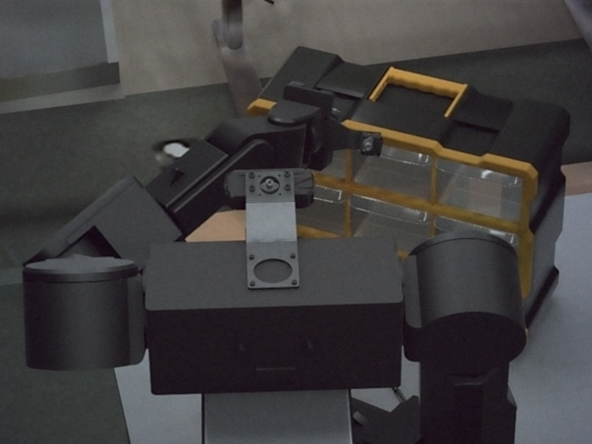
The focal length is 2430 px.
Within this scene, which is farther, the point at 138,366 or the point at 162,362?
the point at 138,366

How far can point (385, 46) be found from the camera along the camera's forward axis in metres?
4.888

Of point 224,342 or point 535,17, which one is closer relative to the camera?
point 224,342

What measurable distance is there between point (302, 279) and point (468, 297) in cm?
16.9

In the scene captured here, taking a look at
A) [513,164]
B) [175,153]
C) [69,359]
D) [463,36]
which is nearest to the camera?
[69,359]

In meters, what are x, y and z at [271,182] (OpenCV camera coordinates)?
(-0.026, -0.041, 2.525)

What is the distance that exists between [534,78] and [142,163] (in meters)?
0.806

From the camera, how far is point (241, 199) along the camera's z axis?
253.6cm

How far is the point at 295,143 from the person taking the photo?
2.959 meters

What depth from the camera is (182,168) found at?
292.0cm

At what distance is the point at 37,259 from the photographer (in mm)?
2844

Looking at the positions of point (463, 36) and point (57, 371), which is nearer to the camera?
point (57, 371)

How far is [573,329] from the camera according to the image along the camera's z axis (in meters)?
3.265

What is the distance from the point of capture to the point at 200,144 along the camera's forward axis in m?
2.940

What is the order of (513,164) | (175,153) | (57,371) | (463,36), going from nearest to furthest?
(513,164) < (57,371) < (175,153) < (463,36)

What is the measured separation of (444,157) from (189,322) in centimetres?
70.0

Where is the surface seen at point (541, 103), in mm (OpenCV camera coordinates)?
(316, -152, 3133)

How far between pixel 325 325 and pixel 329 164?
641mm

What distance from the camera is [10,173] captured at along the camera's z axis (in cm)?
456.8

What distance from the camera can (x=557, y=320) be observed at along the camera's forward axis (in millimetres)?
3279

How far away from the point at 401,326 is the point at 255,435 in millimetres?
185

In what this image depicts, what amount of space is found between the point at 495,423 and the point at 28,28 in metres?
2.214

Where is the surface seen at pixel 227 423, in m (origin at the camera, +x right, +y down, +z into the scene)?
(-0.069, 0.206, 2.479)
